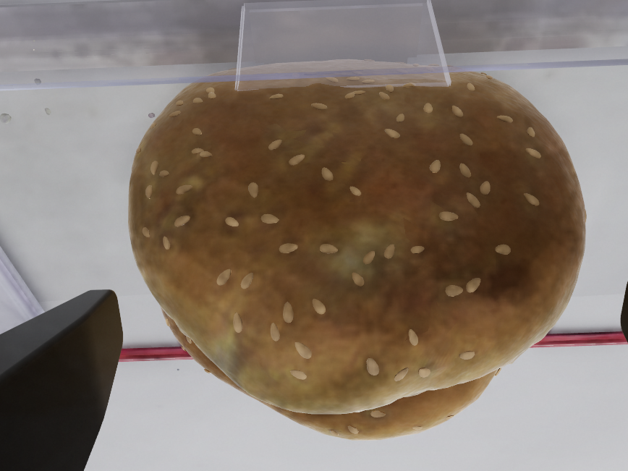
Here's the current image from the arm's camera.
Estimate depth: the clear plastic holder at x=204, y=34. Reply in plain English.
Depth: 5.2 in.

Work out how far the sesame bun at x=368, y=235 is from the spot at pixel x=191, y=434. Reply in plain English.
~11.6 in

How far is the spot at pixel x=513, y=329 to the clear plastic holder at x=204, y=34? Reply in plain English.
About 3.4 in.

Report the depth value at the sesame bun at x=368, y=235. Reply in plain English.
Around 3.9 in.

Which one's nearer, the spot at pixel x=159, y=407 or the spot at pixel x=518, y=303? Reply in plain English.
The spot at pixel x=518, y=303 is nearer the lens.

Which of the two, the spot at pixel x=191, y=434 or the spot at pixel x=513, y=329, is further from the camera? Reply in plain English.
The spot at pixel x=191, y=434.

The spot at pixel x=328, y=456 and the spot at pixel x=215, y=307: which of them is farther from the lens? Reply in plain English.
The spot at pixel x=328, y=456 is farther.

